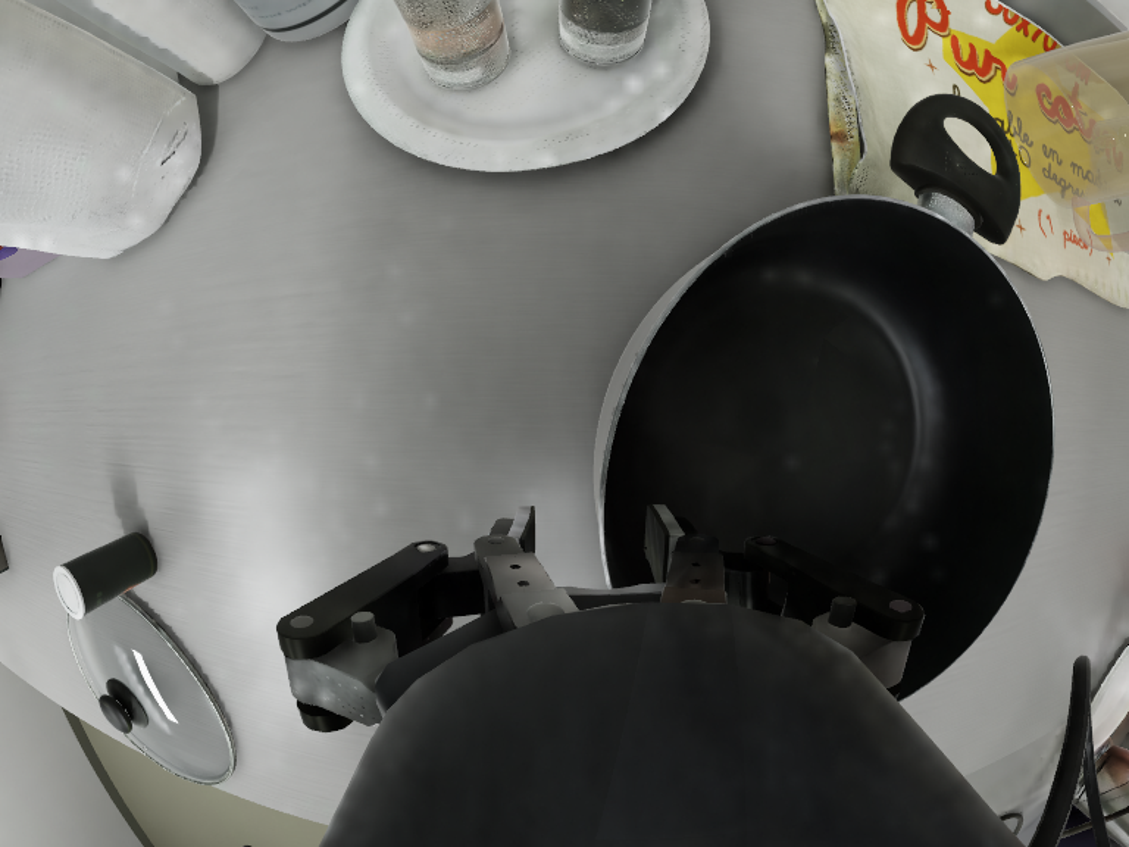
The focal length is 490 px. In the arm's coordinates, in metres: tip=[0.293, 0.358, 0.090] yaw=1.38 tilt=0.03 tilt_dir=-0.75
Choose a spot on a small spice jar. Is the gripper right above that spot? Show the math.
Small spice jar: at (112, 558)
Where the gripper would land: (584, 468)
Offset right in the image ≈ -0.342 m
Offset up in the image ≈ -0.068 m
Image right, in the arm's axes = (cos(yaw), sin(yaw)) = (cos(1.38), sin(1.38)) = (0.190, 0.982)
Image up, in the arm's axes = (-sin(yaw), cos(yaw)) = (-0.982, 0.190)
Move = offset right × image right + offset up × image up = -0.342 × (0.190, 0.982) + (-0.068) × (-0.982, 0.190) = (0.002, -0.349) m
New position = tip + move = (0.293, 0.358) + (0.002, -0.349) = (0.295, 0.009) m
Distance to move = √(0.002² + (-0.349)²) = 0.349 m
Lined up (within 0.02 m)? 0.349 ≥ 0.02, so no
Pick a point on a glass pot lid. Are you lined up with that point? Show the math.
Glass pot lid: at (193, 725)
Where the gripper would land: (584, 468)
Offset right in the image ≈ -0.345 m
Offset up in the image ≈ -0.246 m
Image right, in the arm's axes = (cos(yaw), sin(yaw)) = (cos(1.38), sin(1.38)) = (0.190, 0.982)
Image up, in the arm's axes = (-sin(yaw), cos(yaw)) = (-0.982, 0.190)
Move = offset right × image right + offset up × image up = -0.345 × (0.190, 0.982) + (-0.246) × (-0.982, 0.190) = (0.176, -0.386) m
New position = tip + move = (0.293, 0.358) + (0.176, -0.386) = (0.469, -0.028) m
Distance to move = √(0.176² + (-0.386)²) = 0.424 m
Lined up (within 0.02 m)? 0.424 ≥ 0.02, so no
